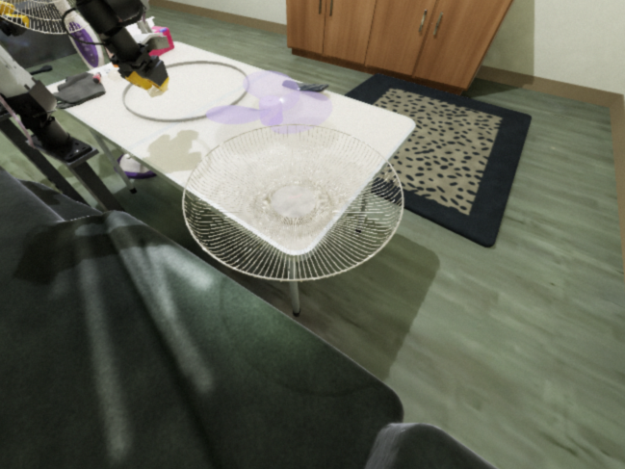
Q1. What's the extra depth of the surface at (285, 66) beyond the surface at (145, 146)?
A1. 159.3 centimeters

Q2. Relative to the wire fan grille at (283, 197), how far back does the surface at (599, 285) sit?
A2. 57.0 centimeters

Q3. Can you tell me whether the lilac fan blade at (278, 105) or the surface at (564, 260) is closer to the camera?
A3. the lilac fan blade at (278, 105)

